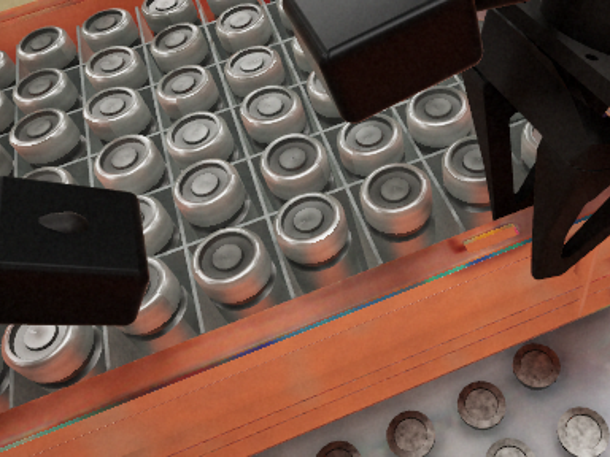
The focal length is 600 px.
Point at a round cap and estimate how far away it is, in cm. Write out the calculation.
Pixel: (593, 437)
Opposite edges: (557, 431), (609, 431)
Size in the image = 609 - 557 = 52 px
Real size ≈ 2.4 cm
Depth = focal length * real size / size in the image = 600 * 2.4 / 52 = 27.7 cm
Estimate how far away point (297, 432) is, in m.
0.308
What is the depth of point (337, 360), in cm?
28.7
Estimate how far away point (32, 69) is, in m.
0.381
